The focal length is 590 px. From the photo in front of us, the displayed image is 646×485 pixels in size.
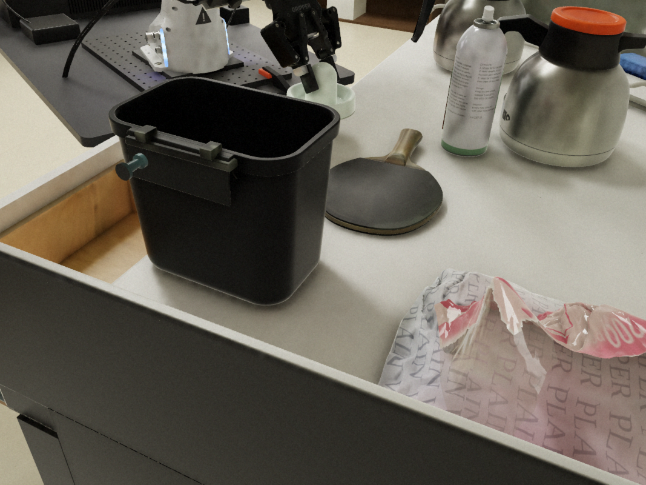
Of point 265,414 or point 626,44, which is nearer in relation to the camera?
point 265,414

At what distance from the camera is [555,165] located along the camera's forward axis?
0.819 metres

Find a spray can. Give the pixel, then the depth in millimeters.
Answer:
(476, 125), 809 millimeters

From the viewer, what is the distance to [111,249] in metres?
0.908

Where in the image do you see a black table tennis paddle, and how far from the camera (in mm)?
(371, 185), 738 mm

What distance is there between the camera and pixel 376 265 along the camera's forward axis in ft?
2.059

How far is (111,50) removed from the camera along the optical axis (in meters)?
1.354

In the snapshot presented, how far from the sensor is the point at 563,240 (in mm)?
677

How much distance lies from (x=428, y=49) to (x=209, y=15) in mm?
454

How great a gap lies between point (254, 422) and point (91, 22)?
101.6cm

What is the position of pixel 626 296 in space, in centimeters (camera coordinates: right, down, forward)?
(30.4, 5.4, 60.1)

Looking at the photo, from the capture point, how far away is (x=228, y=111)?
0.599 metres

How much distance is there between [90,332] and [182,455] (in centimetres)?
10.8

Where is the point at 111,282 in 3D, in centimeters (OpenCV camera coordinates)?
(-30.4, 5.7, 84.5)

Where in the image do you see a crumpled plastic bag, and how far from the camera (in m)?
[518, 350], 0.379 m

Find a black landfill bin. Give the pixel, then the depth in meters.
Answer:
(234,185), 0.489 meters

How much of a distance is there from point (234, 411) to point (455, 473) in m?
0.131

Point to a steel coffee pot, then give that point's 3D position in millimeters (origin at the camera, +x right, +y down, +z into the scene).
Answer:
(586, 110), at (340, -170, 771)

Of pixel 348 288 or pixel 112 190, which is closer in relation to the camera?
pixel 348 288

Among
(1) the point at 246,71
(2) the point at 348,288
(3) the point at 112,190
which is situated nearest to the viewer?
(2) the point at 348,288

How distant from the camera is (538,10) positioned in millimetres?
1893

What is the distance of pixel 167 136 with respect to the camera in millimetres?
488
